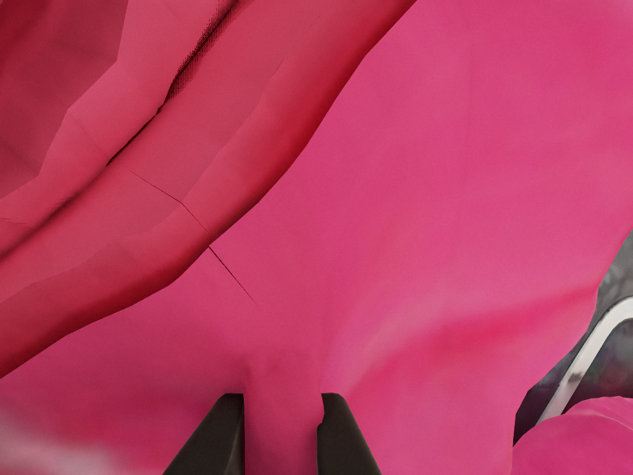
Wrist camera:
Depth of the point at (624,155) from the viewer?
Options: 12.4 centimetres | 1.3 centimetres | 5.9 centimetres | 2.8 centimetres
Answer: 12.4 centimetres
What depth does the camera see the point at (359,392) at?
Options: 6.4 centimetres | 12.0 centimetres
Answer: 12.0 centimetres
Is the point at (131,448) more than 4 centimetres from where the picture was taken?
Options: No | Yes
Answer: Yes
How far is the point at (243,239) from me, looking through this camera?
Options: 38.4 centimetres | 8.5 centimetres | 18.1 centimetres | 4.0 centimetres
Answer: 8.5 centimetres
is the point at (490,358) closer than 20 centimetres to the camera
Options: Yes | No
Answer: Yes
